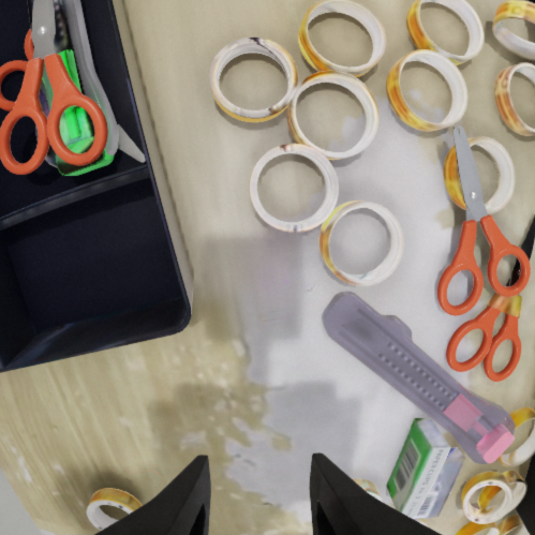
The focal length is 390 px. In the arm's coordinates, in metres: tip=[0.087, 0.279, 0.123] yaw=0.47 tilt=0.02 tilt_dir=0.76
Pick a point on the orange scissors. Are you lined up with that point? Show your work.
Orange scissors: pixel (53, 60)
Going straight down, the gripper lands at: (254, 358)
Error right in the picture ≈ -0.074 m
Error up in the picture ≈ 0.137 m
Picture right, in the arm's axes = (cos(yaw), sin(yaw)) = (cos(0.47), sin(0.47)) = (0.892, 0.453)
Picture up, in the arm's axes = (-sin(yaw), cos(yaw)) = (-0.453, 0.892)
Move = error right · picture right + error up · picture up = -0.074 · (0.892, 0.453) + 0.137 · (-0.453, 0.892) = (-0.128, 0.089) m
Goal = tip + move = (0.087, 0.279) + (-0.128, 0.089) = (-0.041, 0.368) m
Distance to move = √((-0.128)² + 0.089²) = 0.156 m
Lined up (within 0.02 m)? 0.156 ≥ 0.02, so no
